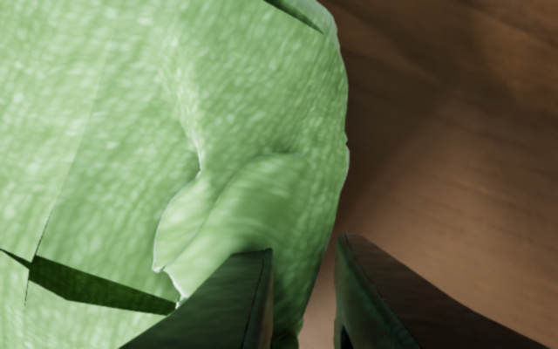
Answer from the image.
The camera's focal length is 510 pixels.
If I'm looking through this camera, how far away is the point at (537, 104)? -> Around 137 millimeters.
Depth to the point at (162, 294), please. -> Around 80 millimeters.
Compute the norm of the vector from the point at (452, 229) to the point at (113, 132). -> Around 103 millimeters.
Which one is less deep in the scene, the point at (31, 298) or the point at (399, 253)? -> The point at (31, 298).
If I'm looking through this camera, how far away is the point at (452, 229)? -> Around 144 millimeters.
